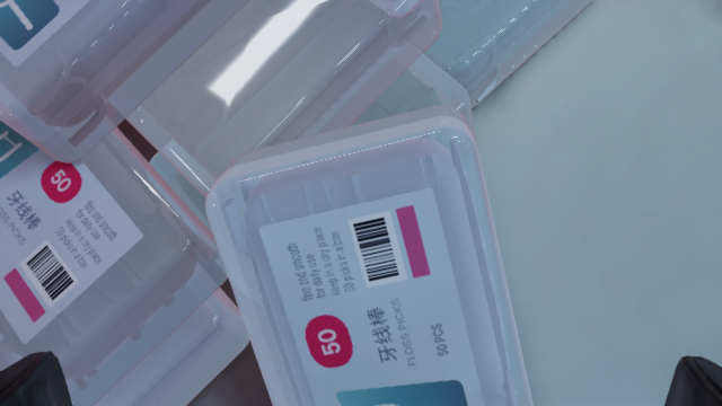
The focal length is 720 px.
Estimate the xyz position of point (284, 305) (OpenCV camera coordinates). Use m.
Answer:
(-0.016, 0.021, 0.150)

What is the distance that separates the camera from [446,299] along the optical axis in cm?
14.8

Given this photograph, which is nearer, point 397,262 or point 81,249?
point 397,262

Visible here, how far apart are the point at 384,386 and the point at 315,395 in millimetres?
15

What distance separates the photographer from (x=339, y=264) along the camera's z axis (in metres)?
0.146

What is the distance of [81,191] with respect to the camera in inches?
6.88

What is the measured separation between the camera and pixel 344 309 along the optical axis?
150 mm

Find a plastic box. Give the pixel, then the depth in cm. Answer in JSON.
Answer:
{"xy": [394, 206], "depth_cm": 14.2}

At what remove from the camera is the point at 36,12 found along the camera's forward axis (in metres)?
0.165

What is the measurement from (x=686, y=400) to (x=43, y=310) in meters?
0.136

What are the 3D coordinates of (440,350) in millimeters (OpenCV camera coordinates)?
(17, 31, 152)

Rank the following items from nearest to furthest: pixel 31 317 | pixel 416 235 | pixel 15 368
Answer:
pixel 15 368 → pixel 416 235 → pixel 31 317

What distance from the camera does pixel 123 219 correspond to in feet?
0.555

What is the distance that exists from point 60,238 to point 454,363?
9.7 centimetres

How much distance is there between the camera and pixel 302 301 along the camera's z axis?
15.0cm

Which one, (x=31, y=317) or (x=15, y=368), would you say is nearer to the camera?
(x=15, y=368)

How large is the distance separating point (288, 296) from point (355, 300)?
0.014 meters

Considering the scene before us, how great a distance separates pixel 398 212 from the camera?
14.2 cm
